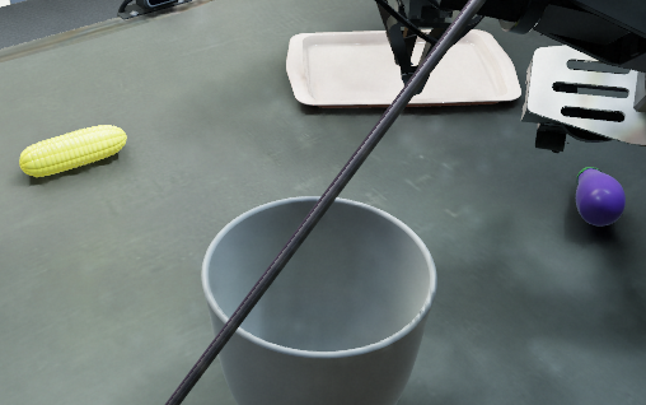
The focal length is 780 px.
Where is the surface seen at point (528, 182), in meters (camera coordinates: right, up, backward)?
(0.172, 0.016, -0.668)

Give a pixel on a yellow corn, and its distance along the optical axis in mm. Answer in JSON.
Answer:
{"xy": [68, 154], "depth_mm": 646}

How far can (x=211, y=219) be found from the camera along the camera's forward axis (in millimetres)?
618

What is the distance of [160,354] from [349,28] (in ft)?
1.646

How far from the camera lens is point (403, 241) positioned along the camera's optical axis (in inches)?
17.57

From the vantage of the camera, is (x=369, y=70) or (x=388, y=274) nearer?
(x=388, y=274)

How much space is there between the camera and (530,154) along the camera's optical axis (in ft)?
2.300

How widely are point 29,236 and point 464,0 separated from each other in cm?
40.2

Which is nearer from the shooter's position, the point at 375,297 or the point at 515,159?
the point at 375,297

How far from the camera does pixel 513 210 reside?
638 millimetres

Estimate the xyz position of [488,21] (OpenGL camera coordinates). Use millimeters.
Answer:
(188, 206, -912)

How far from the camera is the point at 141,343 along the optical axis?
514mm

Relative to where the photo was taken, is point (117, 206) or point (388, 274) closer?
point (388, 274)

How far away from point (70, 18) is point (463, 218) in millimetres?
1252

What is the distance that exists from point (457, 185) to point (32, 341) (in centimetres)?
35.8

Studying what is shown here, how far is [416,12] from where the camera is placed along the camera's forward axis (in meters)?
0.616

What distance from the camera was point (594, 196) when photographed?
0.598m

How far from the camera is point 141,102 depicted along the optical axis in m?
0.756

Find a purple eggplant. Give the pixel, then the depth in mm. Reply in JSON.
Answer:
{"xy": [594, 201], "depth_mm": 597}
